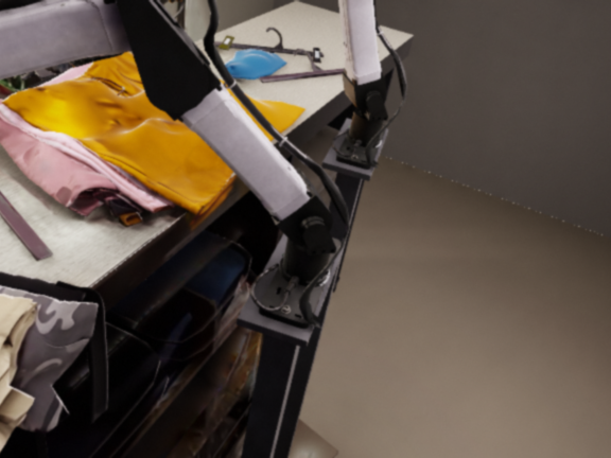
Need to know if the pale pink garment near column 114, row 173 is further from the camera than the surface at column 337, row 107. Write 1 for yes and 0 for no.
0
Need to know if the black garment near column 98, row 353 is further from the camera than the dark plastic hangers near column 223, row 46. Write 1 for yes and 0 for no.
0
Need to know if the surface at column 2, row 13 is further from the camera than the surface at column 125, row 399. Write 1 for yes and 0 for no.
0
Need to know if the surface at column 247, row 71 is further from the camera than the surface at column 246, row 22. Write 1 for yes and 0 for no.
0
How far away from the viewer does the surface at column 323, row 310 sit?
approximately 145 centimeters
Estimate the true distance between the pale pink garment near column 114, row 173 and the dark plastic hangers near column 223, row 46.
approximately 74 centimeters
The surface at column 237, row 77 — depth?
approximately 144 centimeters
